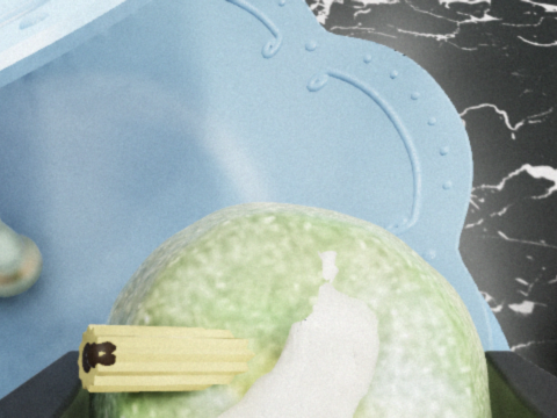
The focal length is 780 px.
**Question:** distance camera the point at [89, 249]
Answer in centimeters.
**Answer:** Its depth is about 17.5cm.

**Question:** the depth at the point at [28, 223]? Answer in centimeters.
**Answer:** Its depth is about 18.1cm.

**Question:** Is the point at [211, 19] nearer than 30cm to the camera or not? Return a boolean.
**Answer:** true

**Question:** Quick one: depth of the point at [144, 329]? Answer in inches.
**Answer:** Depth: 3.1in.

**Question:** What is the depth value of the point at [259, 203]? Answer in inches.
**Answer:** The depth is 4.0in.

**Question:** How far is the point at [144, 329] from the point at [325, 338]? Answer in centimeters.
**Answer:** It comes to 1.9cm.

